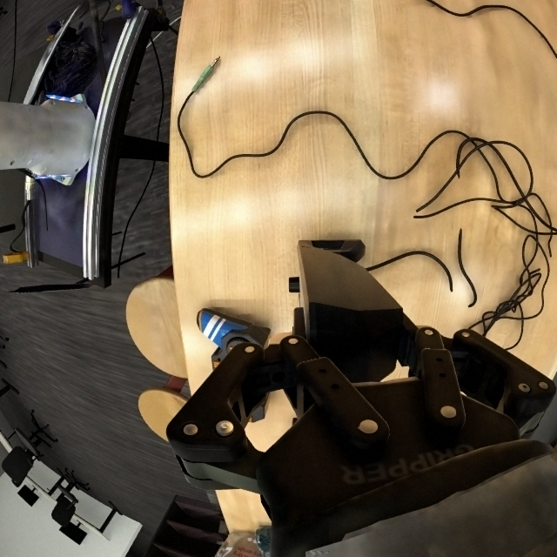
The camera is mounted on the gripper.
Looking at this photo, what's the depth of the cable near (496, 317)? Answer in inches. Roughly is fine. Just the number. 10
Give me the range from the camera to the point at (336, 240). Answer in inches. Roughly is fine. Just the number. 10
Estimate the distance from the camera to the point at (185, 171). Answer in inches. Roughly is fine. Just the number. 11
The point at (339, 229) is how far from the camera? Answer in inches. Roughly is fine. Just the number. 11
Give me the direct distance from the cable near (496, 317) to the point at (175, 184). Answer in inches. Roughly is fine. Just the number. 17
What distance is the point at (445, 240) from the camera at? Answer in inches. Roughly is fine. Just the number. 10
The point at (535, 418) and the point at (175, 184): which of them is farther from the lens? point at (175, 184)
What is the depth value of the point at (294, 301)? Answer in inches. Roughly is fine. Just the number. 12
